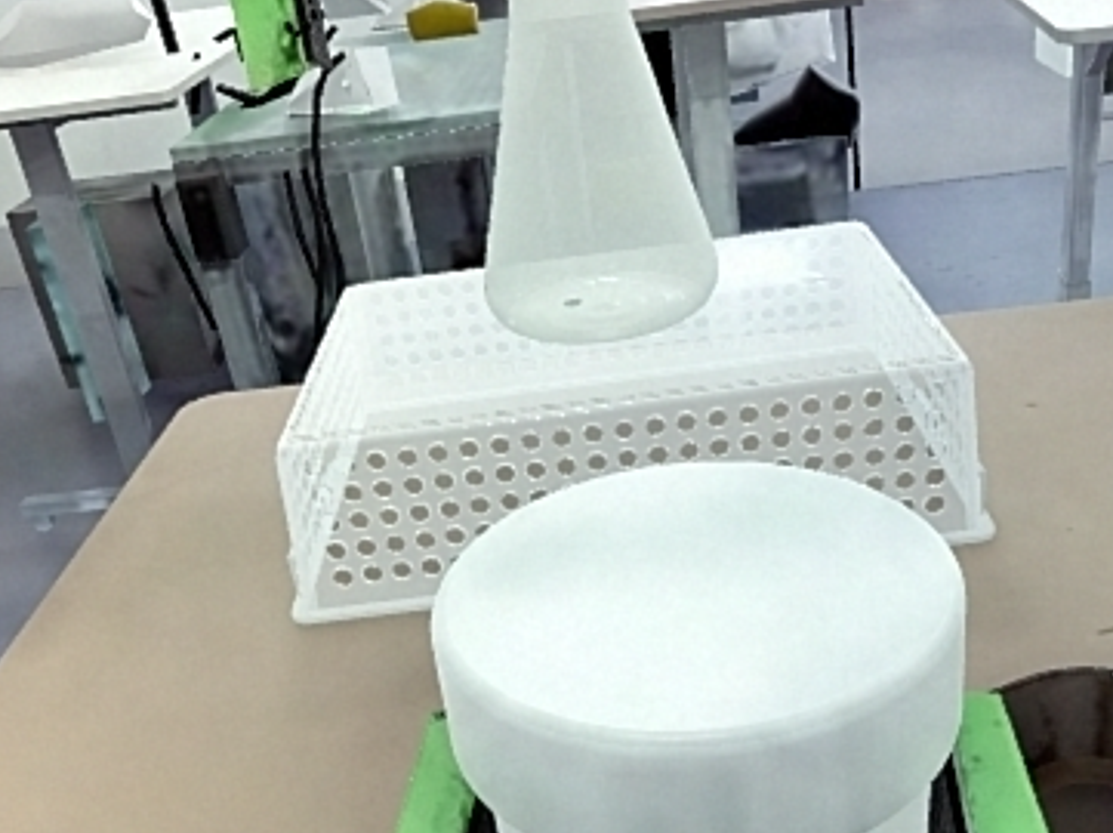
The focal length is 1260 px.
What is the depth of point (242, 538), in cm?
58.1
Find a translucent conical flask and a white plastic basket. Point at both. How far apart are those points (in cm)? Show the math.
Translucent conical flask: pixel (574, 269), depth ≈ 50.7 cm
White plastic basket: pixel (451, 368), depth ≈ 53.1 cm
Gap in the image plane ≈ 6.4 cm
Depth gap = 53.1 - 50.7 = 2.4 cm
Straight-line distance = √(gap in the image plane² + depth gap²) = √(6.4² + 2.4²) = 6.8 cm
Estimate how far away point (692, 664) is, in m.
0.11
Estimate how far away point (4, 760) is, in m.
0.46
